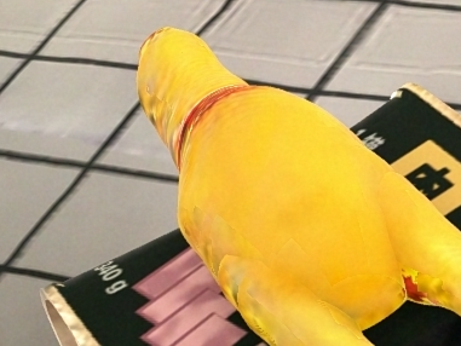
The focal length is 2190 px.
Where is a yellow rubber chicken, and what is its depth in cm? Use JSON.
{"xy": [292, 230], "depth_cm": 39.6}
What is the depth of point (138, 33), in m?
0.60
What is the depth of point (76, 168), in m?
0.56
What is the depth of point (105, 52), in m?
0.60
